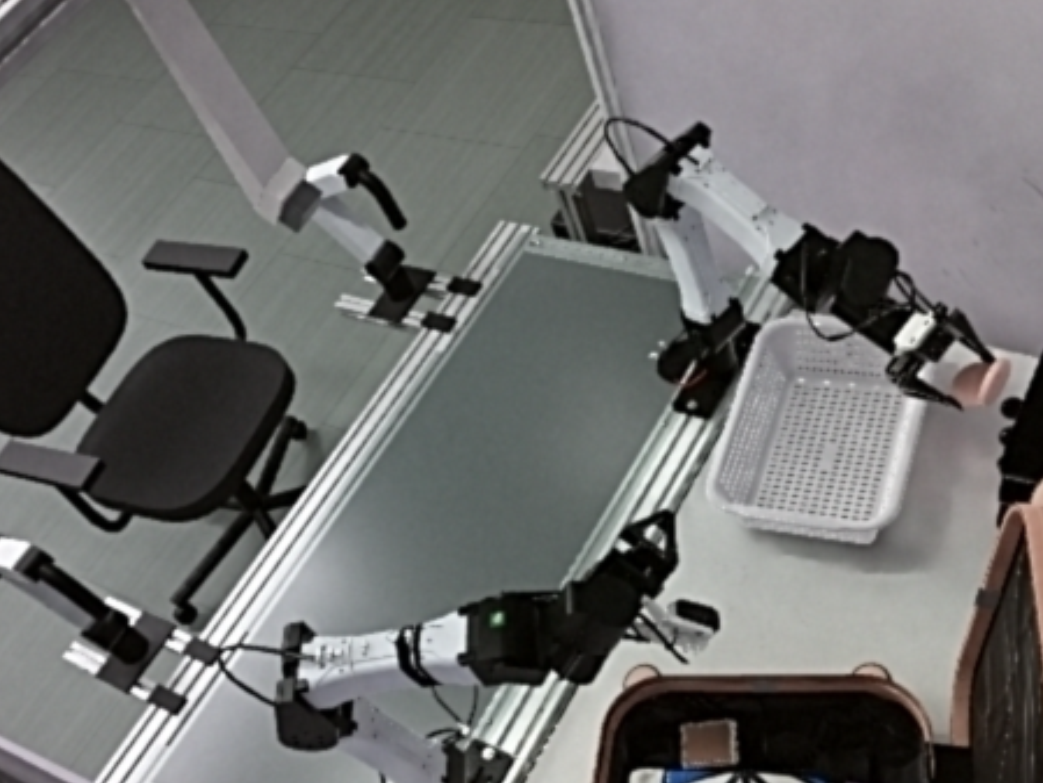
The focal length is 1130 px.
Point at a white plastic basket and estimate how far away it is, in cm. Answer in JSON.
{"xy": [774, 340], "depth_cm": 172.3}
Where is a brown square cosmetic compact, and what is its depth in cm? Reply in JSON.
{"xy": [711, 746], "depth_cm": 142.6}
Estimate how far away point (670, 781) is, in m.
1.38
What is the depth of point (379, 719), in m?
1.28
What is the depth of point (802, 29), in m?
1.47
